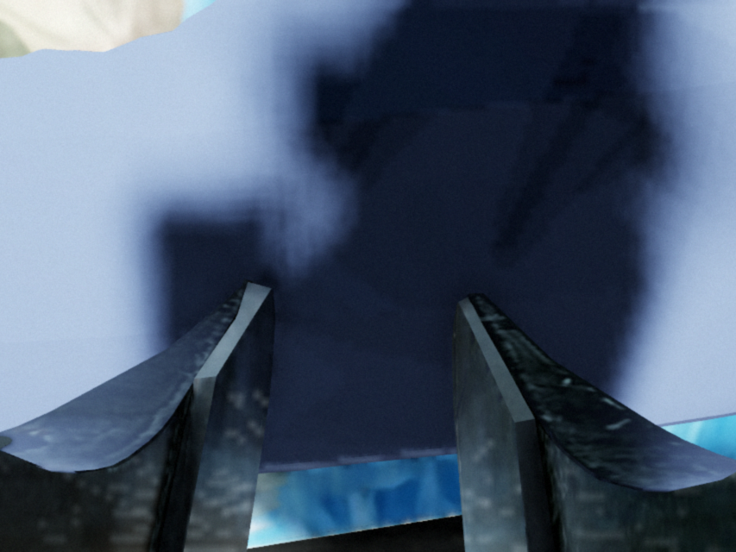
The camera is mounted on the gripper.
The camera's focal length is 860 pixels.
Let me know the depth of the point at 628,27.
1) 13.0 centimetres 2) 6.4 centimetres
1
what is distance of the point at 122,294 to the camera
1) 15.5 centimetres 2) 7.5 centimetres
1
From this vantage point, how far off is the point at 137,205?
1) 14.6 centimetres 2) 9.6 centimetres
1
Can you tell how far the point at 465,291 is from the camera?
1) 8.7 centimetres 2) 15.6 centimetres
2
